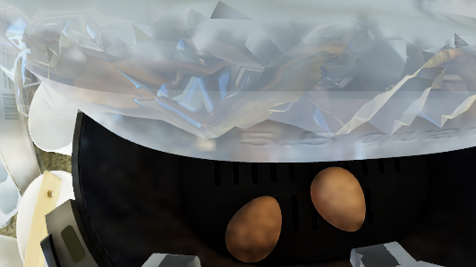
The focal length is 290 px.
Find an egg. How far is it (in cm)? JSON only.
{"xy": [250, 238], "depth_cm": 17.4}
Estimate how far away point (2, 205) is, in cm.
24.1
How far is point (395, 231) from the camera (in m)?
0.21
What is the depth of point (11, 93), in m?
0.22
